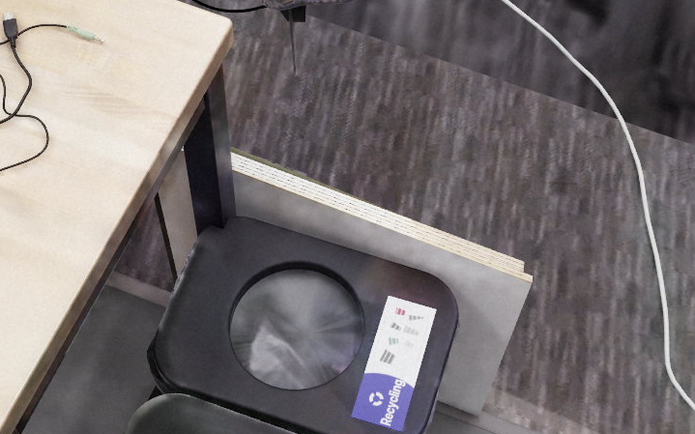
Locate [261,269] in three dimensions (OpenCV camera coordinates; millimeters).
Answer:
(-130, 79, 1760)

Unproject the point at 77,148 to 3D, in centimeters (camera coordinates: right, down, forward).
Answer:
(-30.7, -7.8, 132.7)

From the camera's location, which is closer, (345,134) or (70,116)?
(70,116)

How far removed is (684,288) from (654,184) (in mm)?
244

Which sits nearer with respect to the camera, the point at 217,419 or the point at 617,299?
the point at 217,419

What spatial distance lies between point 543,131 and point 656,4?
1.506 feet

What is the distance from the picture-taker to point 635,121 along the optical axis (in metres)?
2.530

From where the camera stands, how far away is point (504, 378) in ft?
7.345

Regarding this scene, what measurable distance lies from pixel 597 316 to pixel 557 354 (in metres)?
0.120

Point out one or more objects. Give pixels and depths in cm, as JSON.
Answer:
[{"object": "usb plug", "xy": [7, 24], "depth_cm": 139.6}]

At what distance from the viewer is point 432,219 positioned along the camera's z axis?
2.399 m

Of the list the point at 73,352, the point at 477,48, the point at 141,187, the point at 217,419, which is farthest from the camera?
the point at 477,48

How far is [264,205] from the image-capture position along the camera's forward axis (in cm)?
180.4

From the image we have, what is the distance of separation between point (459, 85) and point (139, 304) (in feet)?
2.779

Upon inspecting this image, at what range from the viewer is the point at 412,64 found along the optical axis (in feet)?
8.476

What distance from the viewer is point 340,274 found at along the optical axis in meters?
1.760

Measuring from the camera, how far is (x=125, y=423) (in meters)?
2.173

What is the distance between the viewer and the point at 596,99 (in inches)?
100.57
